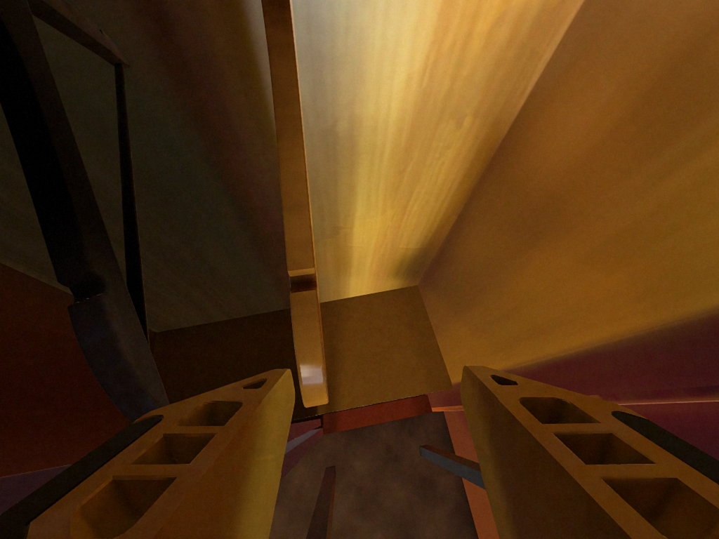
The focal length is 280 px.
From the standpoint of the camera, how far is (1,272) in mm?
647

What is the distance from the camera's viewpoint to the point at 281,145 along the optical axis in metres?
0.152

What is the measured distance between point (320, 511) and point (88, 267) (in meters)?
0.861

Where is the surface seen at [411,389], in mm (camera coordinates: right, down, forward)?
(212, 488, 1147)

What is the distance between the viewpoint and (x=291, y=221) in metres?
0.149

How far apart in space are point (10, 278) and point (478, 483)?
1309 mm

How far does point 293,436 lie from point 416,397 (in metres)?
1.040

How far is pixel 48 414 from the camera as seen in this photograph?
0.708 meters

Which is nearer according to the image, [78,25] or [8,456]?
[78,25]

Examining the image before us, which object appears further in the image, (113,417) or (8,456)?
(113,417)

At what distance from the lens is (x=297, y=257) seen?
14.8 cm

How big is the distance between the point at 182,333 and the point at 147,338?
1.236 m

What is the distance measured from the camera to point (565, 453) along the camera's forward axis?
0.048 meters

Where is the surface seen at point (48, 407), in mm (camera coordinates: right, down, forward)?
(-782, 347, 710)

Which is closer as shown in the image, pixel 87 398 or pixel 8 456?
pixel 8 456

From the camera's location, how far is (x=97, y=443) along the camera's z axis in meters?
0.838

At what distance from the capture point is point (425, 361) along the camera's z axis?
1.202m
